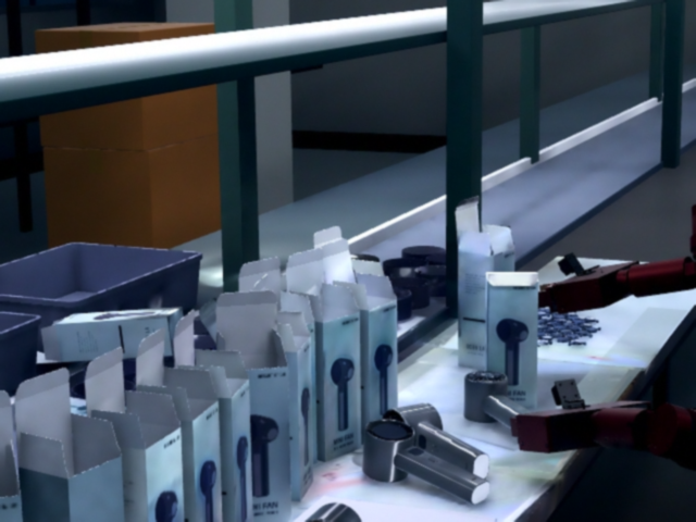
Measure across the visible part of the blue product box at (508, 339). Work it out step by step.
Real size ≈ 7.1 cm
Edges: (485, 339), (536, 339)
Size in pixels = 536 − 485 = 51 px
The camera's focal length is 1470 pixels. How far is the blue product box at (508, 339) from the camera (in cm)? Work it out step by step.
Depth = focal length × real size ÷ size in pixels = 1470 × 7.1 ÷ 51 = 204.6 cm
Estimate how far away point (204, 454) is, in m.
1.45
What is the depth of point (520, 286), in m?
1.99
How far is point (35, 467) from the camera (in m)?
1.28
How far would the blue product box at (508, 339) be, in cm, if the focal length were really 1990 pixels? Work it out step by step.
Depth = focal length × real size ÷ size in pixels = 1990 × 7.1 ÷ 51 = 277.0 cm
